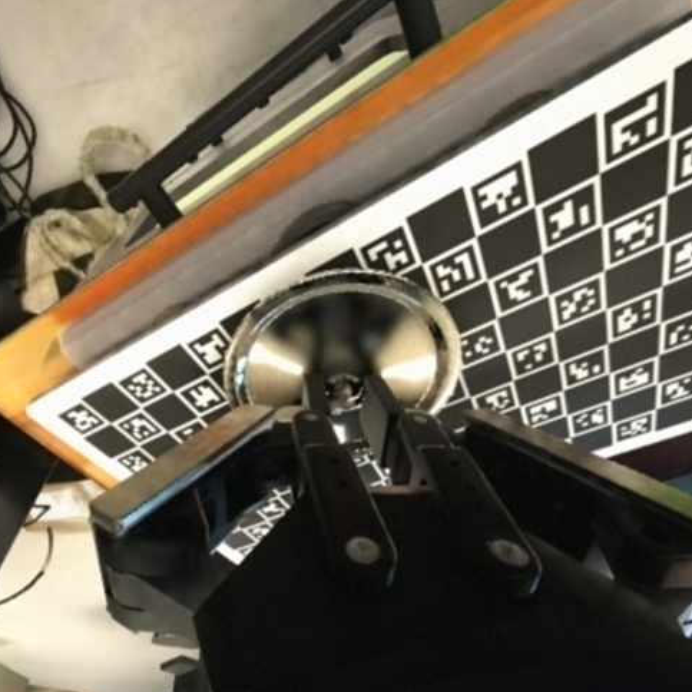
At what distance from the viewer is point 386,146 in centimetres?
17.1

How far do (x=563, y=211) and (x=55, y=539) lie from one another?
1589mm

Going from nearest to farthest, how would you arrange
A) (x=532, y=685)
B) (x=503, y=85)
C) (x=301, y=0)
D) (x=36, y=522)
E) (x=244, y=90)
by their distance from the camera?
(x=532, y=685) → (x=503, y=85) → (x=244, y=90) → (x=301, y=0) → (x=36, y=522)

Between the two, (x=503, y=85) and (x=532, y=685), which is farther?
(x=503, y=85)

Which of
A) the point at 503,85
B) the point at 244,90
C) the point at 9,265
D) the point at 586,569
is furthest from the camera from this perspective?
the point at 9,265

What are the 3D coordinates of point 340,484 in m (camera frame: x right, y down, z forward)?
(-0.003, 0.032, 0.088)

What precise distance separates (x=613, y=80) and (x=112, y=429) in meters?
0.229

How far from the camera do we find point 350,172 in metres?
0.173

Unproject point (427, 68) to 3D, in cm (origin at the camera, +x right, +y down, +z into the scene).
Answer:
(2.6, -10.3, 17.5)

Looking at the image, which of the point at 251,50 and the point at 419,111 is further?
the point at 251,50

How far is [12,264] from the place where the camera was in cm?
67.7

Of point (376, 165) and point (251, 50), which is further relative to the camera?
point (251, 50)

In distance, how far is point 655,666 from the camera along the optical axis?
0.121 feet

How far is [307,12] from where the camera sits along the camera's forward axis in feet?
2.017

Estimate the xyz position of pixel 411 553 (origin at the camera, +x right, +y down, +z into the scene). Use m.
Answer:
(0.011, 0.041, 0.079)

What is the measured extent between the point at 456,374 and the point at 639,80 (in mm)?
103

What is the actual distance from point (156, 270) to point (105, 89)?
603 mm

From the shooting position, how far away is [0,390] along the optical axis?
0.681ft

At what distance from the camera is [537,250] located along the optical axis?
17.3 centimetres

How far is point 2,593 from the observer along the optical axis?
1.257m

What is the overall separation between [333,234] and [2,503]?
2.453 ft

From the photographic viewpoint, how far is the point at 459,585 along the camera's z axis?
7.3 cm

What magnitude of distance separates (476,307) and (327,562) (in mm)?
134
